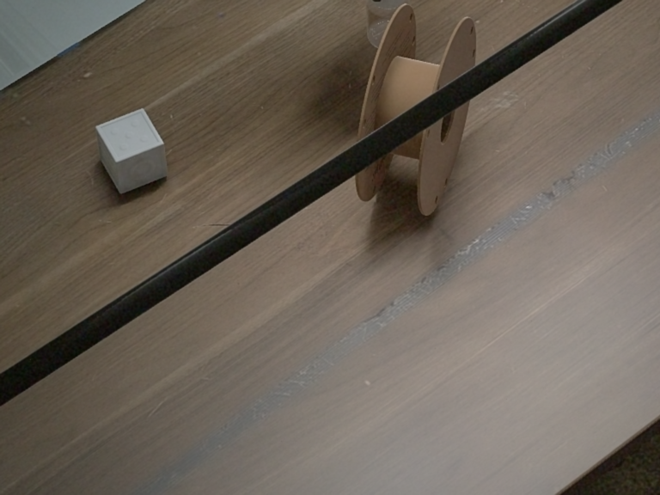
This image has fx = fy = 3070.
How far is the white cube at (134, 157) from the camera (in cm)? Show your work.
True size ≈ 7.2 cm
Edge pixels: (118, 117), (145, 184)
Size in pixels = √((145 - 118)² + (184 - 117)²) = 72 px
Depth = focal length · true size / size in pixels = 3070 · 7.2 / 72 = 307.0 cm
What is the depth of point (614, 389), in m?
2.940
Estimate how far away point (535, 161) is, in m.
3.109
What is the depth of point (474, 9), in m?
3.233
